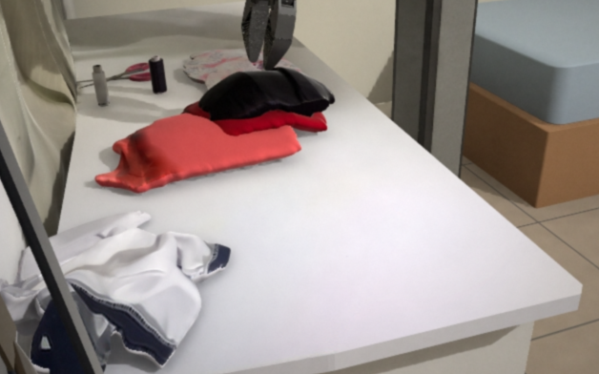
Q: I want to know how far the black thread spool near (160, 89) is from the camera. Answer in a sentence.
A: The distance from the camera to the black thread spool near (160, 89) is 102.7 centimetres.
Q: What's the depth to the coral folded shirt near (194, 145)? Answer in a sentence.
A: In camera coordinates, the coral folded shirt near (194, 145) has a depth of 78.7 centimetres.
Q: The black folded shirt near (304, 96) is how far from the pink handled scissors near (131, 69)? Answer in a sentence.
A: The pink handled scissors near (131, 69) and the black folded shirt near (304, 96) are 42.2 centimetres apart.
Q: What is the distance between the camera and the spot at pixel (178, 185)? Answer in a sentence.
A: The spot at pixel (178, 185) lies at roughly 75.5 centimetres from the camera.
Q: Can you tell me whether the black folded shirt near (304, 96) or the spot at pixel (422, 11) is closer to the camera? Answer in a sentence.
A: Of the two, the black folded shirt near (304, 96) and the spot at pixel (422, 11), the one nearest the camera is the black folded shirt near (304, 96).
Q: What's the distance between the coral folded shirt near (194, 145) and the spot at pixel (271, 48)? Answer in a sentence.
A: Going straight from the coral folded shirt near (194, 145) to the spot at pixel (271, 48) covers 16.2 centimetres.
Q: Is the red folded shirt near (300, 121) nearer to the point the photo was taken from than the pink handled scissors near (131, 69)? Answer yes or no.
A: yes
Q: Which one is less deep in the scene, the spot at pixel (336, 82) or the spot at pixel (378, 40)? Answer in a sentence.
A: Between the spot at pixel (378, 40) and the spot at pixel (336, 82), the nearer to the camera turns out to be the spot at pixel (336, 82).
